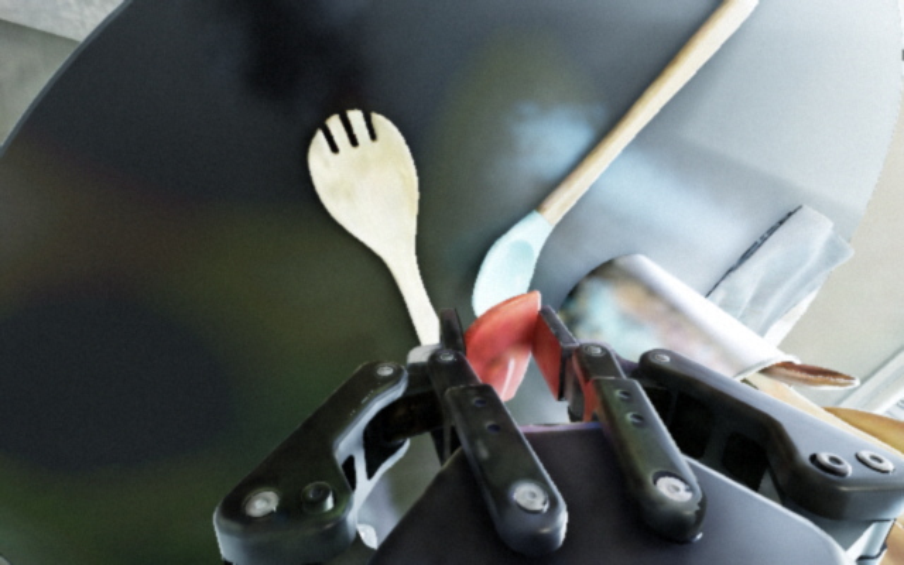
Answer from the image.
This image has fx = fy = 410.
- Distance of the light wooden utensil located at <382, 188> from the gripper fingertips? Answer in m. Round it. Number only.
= 0.14
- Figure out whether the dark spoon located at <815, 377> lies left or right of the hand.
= right
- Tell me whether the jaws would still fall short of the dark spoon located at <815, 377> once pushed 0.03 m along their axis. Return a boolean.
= True
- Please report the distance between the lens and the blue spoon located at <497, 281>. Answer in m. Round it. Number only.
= 0.35
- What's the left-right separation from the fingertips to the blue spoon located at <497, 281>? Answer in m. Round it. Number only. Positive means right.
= 0.04
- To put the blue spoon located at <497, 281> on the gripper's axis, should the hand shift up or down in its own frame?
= down
